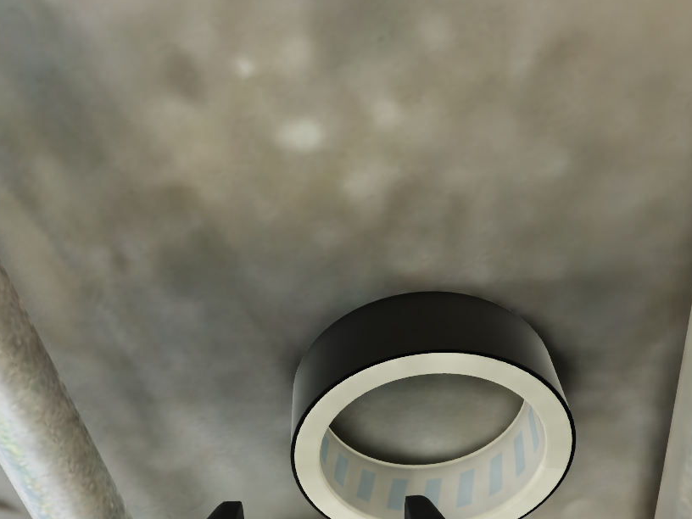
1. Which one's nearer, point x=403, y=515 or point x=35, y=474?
Point x=35, y=474
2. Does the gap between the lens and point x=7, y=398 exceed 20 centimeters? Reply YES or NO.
NO
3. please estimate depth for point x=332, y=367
11.7 centimeters
